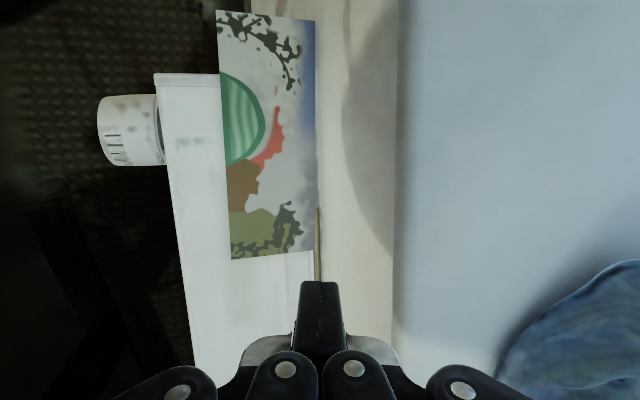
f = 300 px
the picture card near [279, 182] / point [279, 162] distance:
0.7 inches
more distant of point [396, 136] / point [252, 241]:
point [252, 241]
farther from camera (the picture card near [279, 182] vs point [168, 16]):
point [168, 16]
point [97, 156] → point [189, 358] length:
24.9 inches
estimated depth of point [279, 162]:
10.2 inches
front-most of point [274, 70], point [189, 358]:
point [274, 70]
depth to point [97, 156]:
29.3 inches
